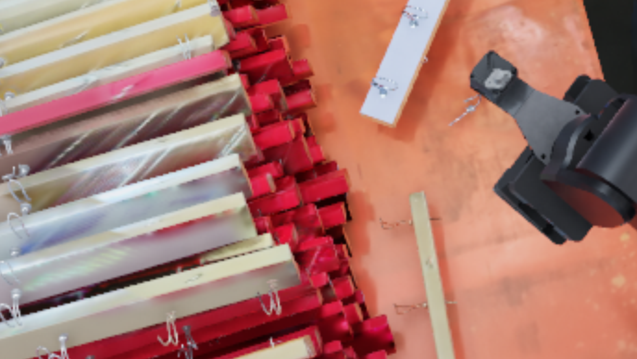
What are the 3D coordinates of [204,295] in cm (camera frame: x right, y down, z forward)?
(-8.9, 9.1, 109.1)

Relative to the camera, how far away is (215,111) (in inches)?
44.47

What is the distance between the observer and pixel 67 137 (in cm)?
112.5

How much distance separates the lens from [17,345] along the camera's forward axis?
43.31 inches

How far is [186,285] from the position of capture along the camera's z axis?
1081mm

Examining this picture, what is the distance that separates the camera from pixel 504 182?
96.2 centimetres

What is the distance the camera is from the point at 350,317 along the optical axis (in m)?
1.208

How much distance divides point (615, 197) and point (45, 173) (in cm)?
49.2

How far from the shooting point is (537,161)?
0.945 metres

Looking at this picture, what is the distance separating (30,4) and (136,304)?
0.937 ft

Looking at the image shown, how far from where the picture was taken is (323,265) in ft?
3.940

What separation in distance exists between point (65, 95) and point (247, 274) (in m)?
0.218

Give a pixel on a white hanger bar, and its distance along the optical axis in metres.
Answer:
(428,10), 1.310 metres

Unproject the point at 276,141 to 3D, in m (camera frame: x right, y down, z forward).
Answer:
(-0.036, -0.033, 1.188)
